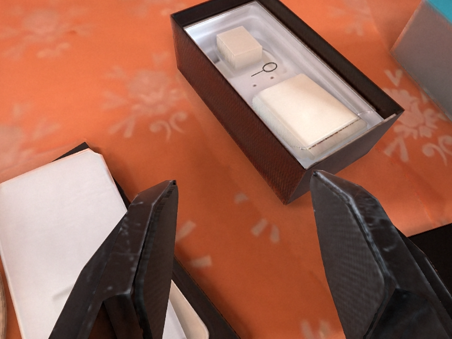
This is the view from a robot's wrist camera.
Is the flat dark box near column 214, row 316 beyond where the jaws end up after a 1.4 centimetres advance along their pointing direction?
Options: Yes | No
Yes
L/R offset to the cream rectangular block near column 301, row 100 from the tips?
Options: right by 5.6 centimetres | left by 5.6 centimetres
right by 5.6 centimetres
How distant is the small cream block near column 241, row 41 from the gripper fingertips?
Options: 12.4 centimetres | 7.6 centimetres | 20.3 centimetres | 33.1 centimetres
20.3 centimetres
what sideways move puts the gripper in line with the spot at column 375, row 139?
Options: left by 11.6 centimetres | right by 11.6 centimetres
right by 11.6 centimetres
With respect to the gripper, is the flat dark box near column 214, row 316 located on the left or on the right?
Options: left | right
left
distance gripper fingertips→the open phone box near column 223, row 106?
Options: 16.0 centimetres | 7.9 centimetres
16.0 centimetres
